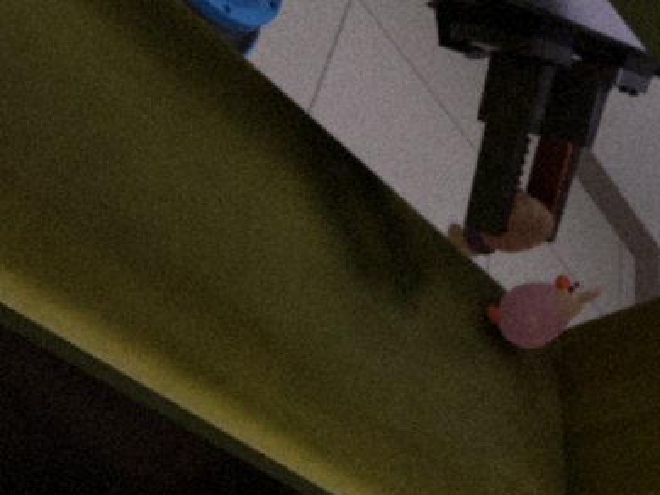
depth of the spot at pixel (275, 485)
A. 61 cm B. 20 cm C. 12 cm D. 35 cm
A
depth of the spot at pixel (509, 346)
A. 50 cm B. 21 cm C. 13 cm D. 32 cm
A
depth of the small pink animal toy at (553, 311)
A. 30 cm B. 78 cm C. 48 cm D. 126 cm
C
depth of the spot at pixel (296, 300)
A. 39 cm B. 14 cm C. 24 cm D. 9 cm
A
